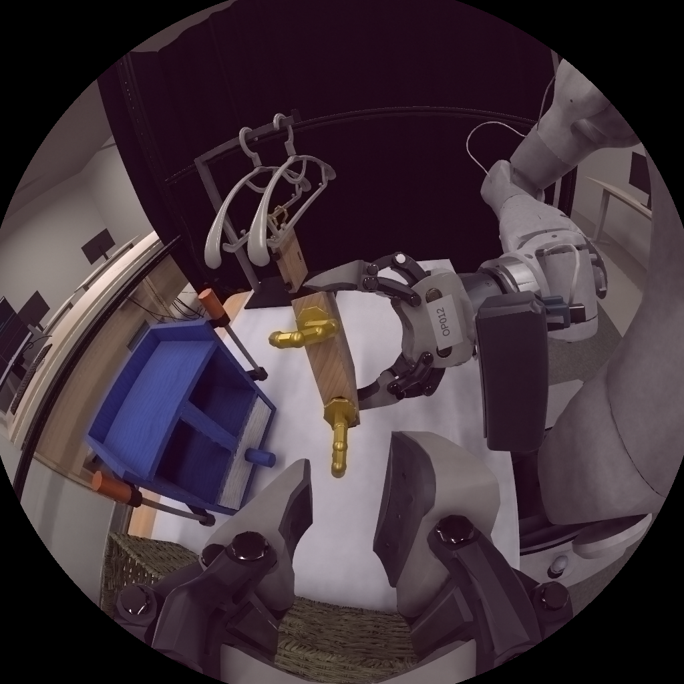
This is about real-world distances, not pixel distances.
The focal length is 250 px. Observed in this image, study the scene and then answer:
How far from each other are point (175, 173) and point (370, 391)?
65.14 inches

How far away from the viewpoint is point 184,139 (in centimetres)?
95.8

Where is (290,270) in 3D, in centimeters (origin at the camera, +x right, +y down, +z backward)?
(-10.2, -14.3, -47.7)

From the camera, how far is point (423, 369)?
16.7 centimetres

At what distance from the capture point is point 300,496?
2.50 inches

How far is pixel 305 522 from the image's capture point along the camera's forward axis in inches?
2.63

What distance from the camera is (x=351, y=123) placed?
92.1 cm

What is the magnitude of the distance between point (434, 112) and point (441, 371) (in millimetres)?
1071

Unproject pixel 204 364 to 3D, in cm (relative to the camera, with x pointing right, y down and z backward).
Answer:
(-13.7, 2.2, -21.9)

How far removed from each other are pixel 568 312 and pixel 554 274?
0.137 m

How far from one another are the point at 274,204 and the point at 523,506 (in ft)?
5.789

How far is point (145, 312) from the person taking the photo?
47.16 inches

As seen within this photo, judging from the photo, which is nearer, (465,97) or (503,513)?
(503,513)

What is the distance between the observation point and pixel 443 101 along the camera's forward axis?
28.52 inches

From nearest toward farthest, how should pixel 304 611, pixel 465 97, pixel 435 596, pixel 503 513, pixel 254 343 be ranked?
pixel 435 596, pixel 304 611, pixel 503 513, pixel 254 343, pixel 465 97

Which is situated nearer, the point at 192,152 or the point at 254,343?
the point at 254,343

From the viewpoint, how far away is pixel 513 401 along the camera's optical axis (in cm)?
8.0

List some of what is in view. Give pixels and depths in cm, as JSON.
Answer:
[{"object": "wooden panel", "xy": [290, 252], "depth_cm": 47.2}, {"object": "cup hook", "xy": [335, 414], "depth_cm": 13.4}, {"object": "blue box", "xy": [201, 397], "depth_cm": 31.5}, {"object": "orange-handled clamp", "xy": [121, 495], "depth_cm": 9.9}]
